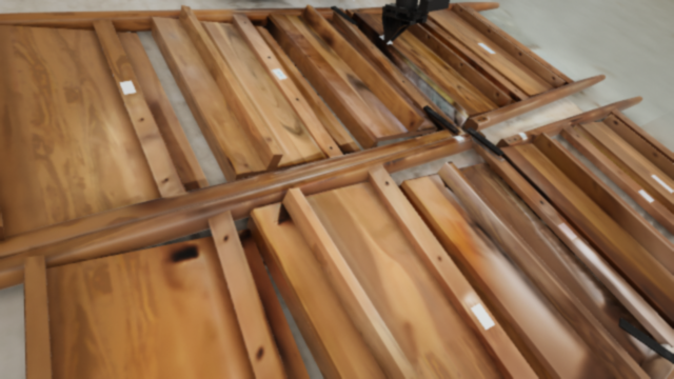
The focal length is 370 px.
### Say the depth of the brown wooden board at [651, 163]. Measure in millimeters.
It's about 1120 millimeters away.

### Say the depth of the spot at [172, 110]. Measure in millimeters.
It's about 750 millimeters away.

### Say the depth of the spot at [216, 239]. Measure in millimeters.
It's about 564 millimeters away.

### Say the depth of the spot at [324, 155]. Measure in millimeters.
It's about 767 millimeters away.

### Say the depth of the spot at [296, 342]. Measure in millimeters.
It's about 538 millimeters away.

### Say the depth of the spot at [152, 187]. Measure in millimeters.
It's about 611 millimeters away.

